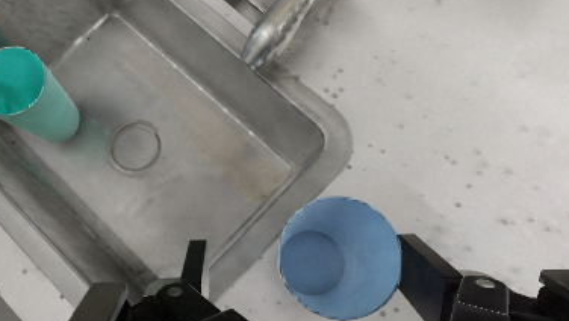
For the log: distance between the turquoise cup at 24,85 and the spot at pixel 261,179?
A) 7.4 inches
B) 1.9 inches
C) 3.8 inches
A
How far is the blue cup at 348,283 from the spot at pixel 329,274?
A) 0.7 inches
B) 1.9 inches
C) 3.1 inches
D) 1.1 inches
A
The spot at pixel 271,238 and the spot at pixel 191,74: distance?
A) 6.4 inches
B) 3.2 inches
A
Determine whether the turquoise cup at 24,85 is positioned at a distance of less than 6 inches from the camera.
A) Yes
B) No
B
